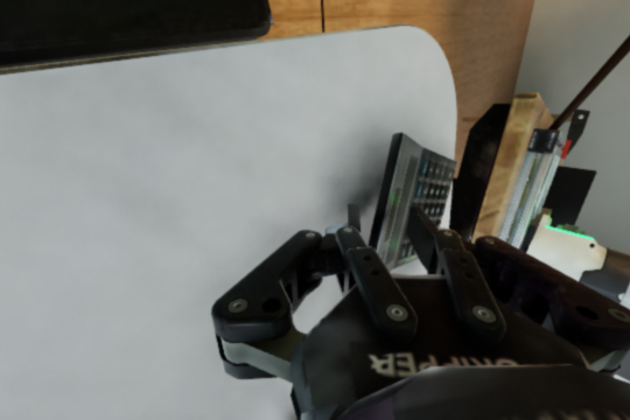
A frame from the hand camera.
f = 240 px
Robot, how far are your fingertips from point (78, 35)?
28.4cm
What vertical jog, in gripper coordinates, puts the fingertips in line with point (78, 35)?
up 12.3cm
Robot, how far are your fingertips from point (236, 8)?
28.6cm
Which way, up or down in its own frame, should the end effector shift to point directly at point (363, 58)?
up
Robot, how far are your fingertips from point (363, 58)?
9.8cm
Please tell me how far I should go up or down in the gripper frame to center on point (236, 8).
up 16.7cm
